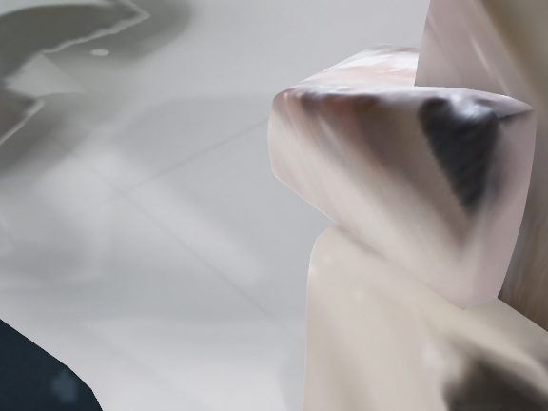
the wrapped pack near 379,146 camera depth (inches): 22
measured depth of pixel 326,126 (inches): 23
pixel 401,196 depth (inches): 22
which nearer pixel 501,97 vs pixel 304,181: pixel 501,97
Distance (the wrapped pack near 379,146, pixel 472,222) (inches): 3
pixel 354,296 z-depth (inches): 24
